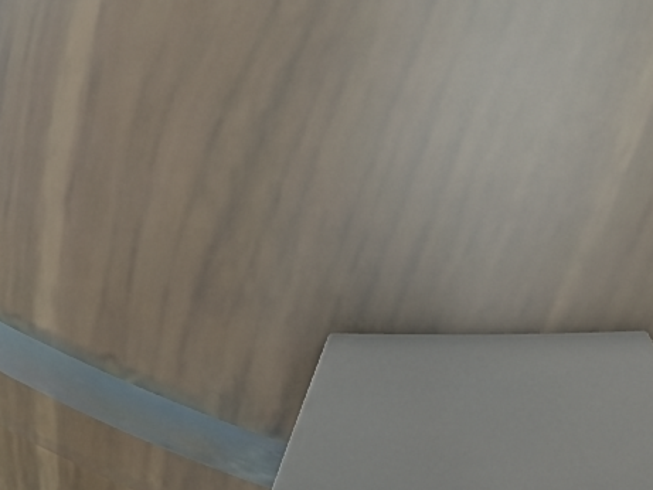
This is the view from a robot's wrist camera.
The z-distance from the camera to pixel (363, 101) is 11.0 centimeters.
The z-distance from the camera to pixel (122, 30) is 11.4 centimeters.
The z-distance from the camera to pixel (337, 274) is 12.2 centimeters.
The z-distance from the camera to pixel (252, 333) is 13.1 centimeters.
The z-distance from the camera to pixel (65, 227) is 13.2 centimeters.
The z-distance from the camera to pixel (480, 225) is 11.3 centimeters.
